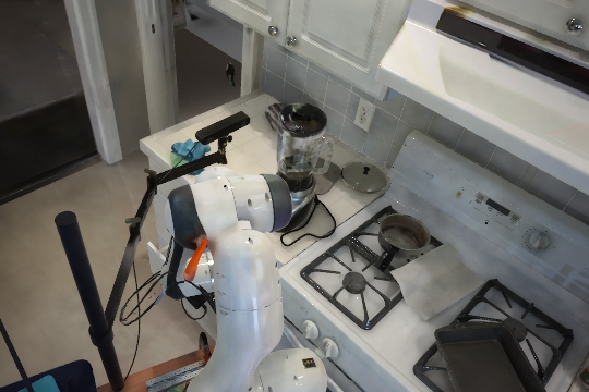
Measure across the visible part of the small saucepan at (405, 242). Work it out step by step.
Real size ~ 15.9 cm
Edge pixels: (378, 242), (429, 242)
Size in pixels = 429 - 378 = 51 px
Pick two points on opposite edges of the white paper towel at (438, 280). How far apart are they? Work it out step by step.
Real size ~ 17.1 cm
Edge pixels: (423, 254), (452, 304)
Size in pixels = sqrt((452 - 423)**2 + (304 - 254)**2) = 58 px
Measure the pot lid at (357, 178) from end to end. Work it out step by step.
Real size ~ 16.2 cm
Edge pixels: (342, 178), (386, 178)
Size in pixels = 386 - 342 = 44 px
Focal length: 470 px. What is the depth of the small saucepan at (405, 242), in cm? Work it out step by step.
Depth = focal length * real size / size in pixels = 470 * 15.9 / 51 = 146.5 cm
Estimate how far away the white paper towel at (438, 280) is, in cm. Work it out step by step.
Depth = focal length * real size / size in pixels = 470 * 17.1 / 58 = 138.6 cm
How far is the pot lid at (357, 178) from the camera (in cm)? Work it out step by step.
Depth = focal length * real size / size in pixels = 470 * 16.2 / 44 = 173.0 cm
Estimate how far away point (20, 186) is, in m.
2.808
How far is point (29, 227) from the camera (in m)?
2.603
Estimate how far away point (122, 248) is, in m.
2.553
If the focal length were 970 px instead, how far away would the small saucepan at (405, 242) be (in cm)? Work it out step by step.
Depth = focal length * real size / size in pixels = 970 * 15.9 / 51 = 302.4 cm
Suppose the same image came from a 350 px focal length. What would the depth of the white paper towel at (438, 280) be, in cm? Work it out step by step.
Depth = focal length * real size / size in pixels = 350 * 17.1 / 58 = 103.2 cm
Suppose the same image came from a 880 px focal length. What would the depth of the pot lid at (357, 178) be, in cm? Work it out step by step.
Depth = focal length * real size / size in pixels = 880 * 16.2 / 44 = 324.0 cm
